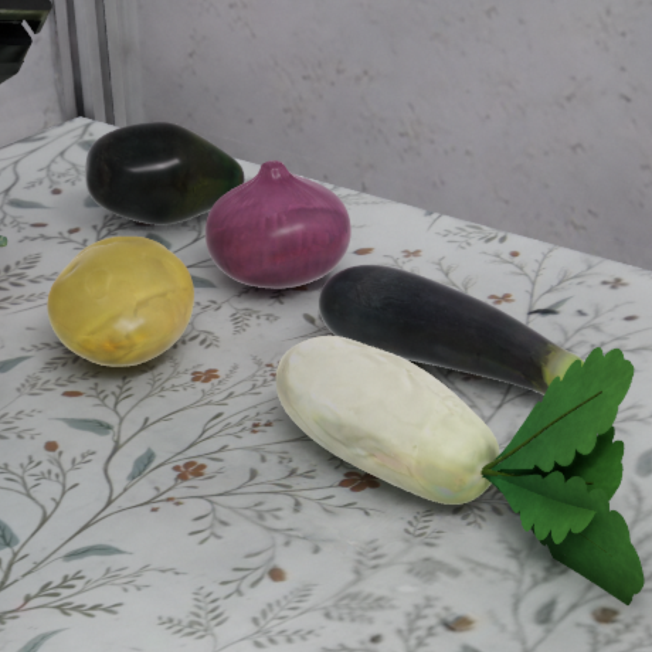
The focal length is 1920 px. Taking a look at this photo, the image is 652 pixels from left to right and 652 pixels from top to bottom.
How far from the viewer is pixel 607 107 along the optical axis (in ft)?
3.54

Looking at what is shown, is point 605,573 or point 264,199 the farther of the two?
point 264,199

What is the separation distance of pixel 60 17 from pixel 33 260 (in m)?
0.29

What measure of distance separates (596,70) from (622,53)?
21 millimetres

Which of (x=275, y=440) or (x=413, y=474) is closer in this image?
(x=413, y=474)

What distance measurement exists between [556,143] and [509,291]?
14.3cm

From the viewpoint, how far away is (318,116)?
1.23 m

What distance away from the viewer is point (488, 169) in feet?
3.78

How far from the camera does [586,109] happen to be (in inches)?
42.91

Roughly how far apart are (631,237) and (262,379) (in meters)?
0.28

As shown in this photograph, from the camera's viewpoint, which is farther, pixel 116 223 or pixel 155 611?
pixel 116 223

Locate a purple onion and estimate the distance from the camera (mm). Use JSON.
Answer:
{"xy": [281, 231], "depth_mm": 979}

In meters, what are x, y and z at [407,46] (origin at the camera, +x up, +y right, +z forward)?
(0.169, 0.049, 1.160)

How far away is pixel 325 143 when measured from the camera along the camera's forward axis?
123.1 cm

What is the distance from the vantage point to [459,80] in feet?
3.75

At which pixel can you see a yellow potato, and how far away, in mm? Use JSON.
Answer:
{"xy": [155, 295], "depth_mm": 914}

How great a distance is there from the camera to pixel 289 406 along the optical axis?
854mm

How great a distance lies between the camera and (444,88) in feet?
3.78

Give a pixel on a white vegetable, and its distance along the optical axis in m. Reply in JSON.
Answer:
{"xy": [349, 380], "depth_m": 0.824}

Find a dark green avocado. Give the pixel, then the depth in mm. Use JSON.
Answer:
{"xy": [189, 177], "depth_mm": 1076}

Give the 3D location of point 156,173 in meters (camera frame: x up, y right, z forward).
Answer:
(0.085, -0.094, 1.071)
